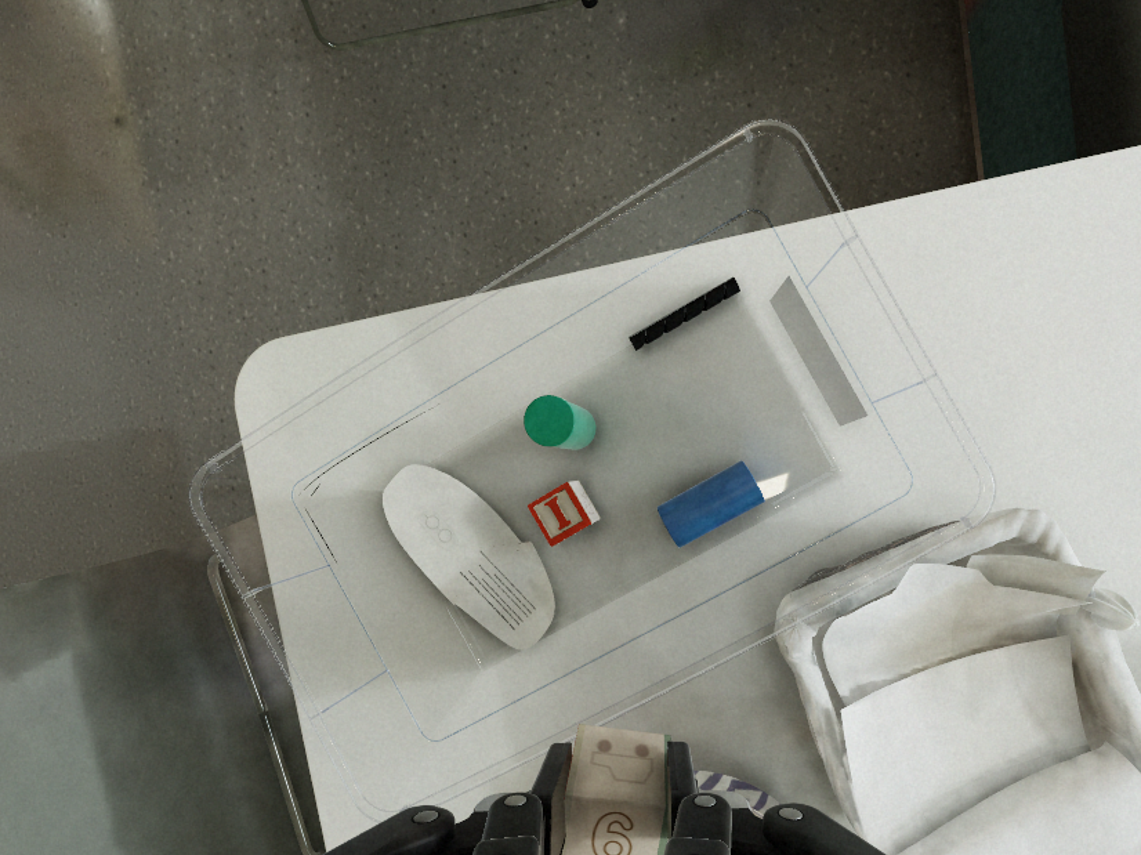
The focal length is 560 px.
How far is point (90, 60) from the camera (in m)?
1.16
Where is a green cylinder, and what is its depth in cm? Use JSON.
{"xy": [550, 423], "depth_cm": 30.7}
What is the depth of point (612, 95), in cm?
107.0
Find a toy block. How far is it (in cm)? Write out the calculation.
Position in the image: (565, 507)
Edges: (538, 526), (588, 497)
Size in the image = sqrt((588 - 538)^2 + (526 - 497)^2) = 58 px
True size ≈ 3.7 cm
Depth = focal length * true size / size in the image = 560 * 3.7 / 58 = 35.7 cm
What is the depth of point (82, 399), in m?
1.20
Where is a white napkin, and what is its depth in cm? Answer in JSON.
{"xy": [963, 604], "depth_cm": 26.9}
